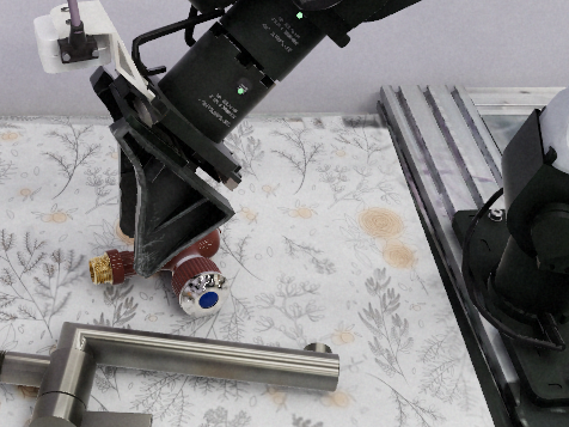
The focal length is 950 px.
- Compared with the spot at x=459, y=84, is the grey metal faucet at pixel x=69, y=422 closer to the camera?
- Yep
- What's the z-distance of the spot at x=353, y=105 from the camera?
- The picture puts the spot at x=353, y=105 at a depth of 98.5 cm.
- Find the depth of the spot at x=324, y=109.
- Looking through the camera, the spot at x=324, y=109 is about 98.0 cm away.
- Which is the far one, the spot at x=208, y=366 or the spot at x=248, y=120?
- Of the spot at x=208, y=366 and the spot at x=248, y=120, the more distant from the viewpoint is the spot at x=248, y=120.
